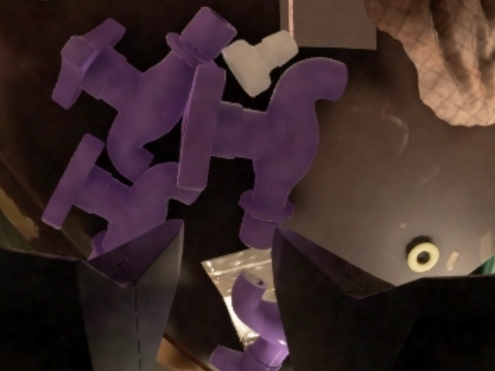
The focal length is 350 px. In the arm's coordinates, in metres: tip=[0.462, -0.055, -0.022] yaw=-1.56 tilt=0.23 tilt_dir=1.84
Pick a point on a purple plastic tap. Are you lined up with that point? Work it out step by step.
Purple plastic tap: at (253, 313)
Going straight down, the gripper lands at: (255, 174)
Error right in the picture ≈ 0.011 m
Error up in the picture ≈ -0.069 m
Picture right, in the arm's axes = (cos(yaw), sin(yaw)) = (cos(-1.56), sin(-1.56)) = (0.011, -1.000)
Picture up, in the arm's axes = (-sin(yaw), cos(yaw)) = (1.000, 0.011)
Move = error right × picture right + error up × picture up = 0.011 × (0.011, -1.000) + (-0.069) × (1.000, 0.011) = (-0.069, -0.012) m
Goal = tip + move = (0.462, -0.055) + (-0.069, -0.012) = (0.393, -0.067) m
Distance to move = √((-0.069)² + (-0.012)²) = 0.070 m
Lined up (within 0.02 m)? 0.070 ≥ 0.02, so no
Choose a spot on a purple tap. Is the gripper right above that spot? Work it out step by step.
Purple tap: at (286, 116)
Going straight down, the gripper lands at: (255, 174)
Error right in the picture ≈ 0.011 m
Error up in the picture ≈ 0.036 m
Picture right, in the arm's axes = (cos(yaw), sin(yaw)) = (cos(-1.56), sin(-1.56)) = (0.011, -1.000)
Picture up, in the arm's axes = (-sin(yaw), cos(yaw)) = (1.000, 0.011)
Move = error right × picture right + error up × picture up = 0.011 × (0.011, -1.000) + 0.036 × (1.000, 0.011) = (0.036, -0.011) m
Goal = tip + move = (0.462, -0.055) + (0.036, -0.011) = (0.498, -0.066) m
Distance to move = √(0.036² + (-0.011)²) = 0.038 m
Lined up (within 0.02 m)? 0.038 ≥ 0.02, so no
